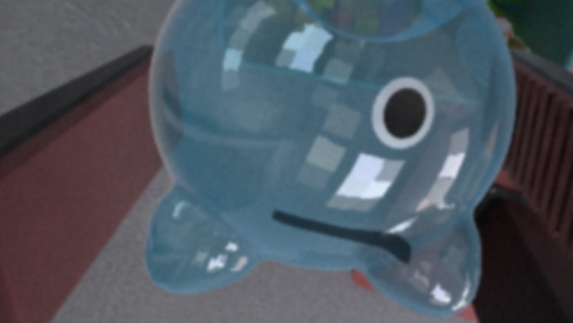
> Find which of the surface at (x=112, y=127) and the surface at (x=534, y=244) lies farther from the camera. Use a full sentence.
Seen from the camera, of the surface at (x=112, y=127) and the surface at (x=534, y=244) the further one is the surface at (x=534, y=244).
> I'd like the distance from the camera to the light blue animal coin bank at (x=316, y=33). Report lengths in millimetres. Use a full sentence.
Relative to the camera, the light blue animal coin bank at (x=316, y=33) sits at a depth of 74mm.
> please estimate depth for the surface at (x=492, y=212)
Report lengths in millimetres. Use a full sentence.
The camera's distance to the surface at (x=492, y=212) comes out to 850mm.
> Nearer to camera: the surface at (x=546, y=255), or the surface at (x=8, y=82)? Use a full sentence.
Checking the surface at (x=546, y=255) against the surface at (x=8, y=82), the one with less depth is the surface at (x=546, y=255).
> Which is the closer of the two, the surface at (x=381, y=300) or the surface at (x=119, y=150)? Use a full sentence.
Measured from the camera, the closer of the surface at (x=381, y=300) and the surface at (x=119, y=150) is the surface at (x=119, y=150).
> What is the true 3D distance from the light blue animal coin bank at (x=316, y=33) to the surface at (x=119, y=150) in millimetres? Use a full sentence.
distance from the light blue animal coin bank at (x=316, y=33) to the surface at (x=119, y=150) is roughly 39mm
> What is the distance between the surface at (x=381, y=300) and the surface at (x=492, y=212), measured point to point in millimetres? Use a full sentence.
The actual distance between the surface at (x=381, y=300) and the surface at (x=492, y=212) is close to 356mm.
